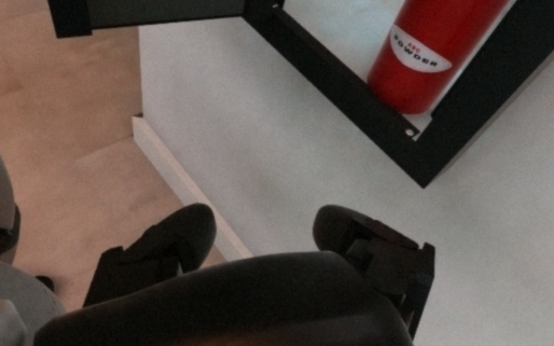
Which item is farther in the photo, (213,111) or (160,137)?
(160,137)

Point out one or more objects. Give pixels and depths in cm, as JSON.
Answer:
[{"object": "red fire extinguisher", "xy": [420, 70], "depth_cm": 38.1}]

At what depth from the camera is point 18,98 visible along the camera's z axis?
45.74 inches

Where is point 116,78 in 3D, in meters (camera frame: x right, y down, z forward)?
(-0.494, -0.293, 1.285)

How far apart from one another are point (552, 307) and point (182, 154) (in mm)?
780

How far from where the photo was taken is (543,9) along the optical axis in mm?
274

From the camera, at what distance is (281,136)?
2.126ft

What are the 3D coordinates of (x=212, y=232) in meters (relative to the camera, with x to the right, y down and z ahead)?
(-0.028, 0.026, 0.183)

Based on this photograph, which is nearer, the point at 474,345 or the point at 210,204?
the point at 474,345

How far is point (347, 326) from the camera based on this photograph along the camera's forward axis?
87 millimetres

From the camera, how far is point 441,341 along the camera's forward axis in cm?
57.6

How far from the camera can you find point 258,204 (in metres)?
0.811

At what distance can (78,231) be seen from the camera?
98.7 centimetres

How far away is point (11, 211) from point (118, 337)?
59.9cm

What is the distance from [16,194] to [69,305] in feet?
1.042

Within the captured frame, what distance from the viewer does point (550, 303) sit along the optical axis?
423 mm

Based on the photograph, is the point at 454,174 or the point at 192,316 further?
the point at 454,174

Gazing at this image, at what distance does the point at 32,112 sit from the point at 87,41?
333 mm
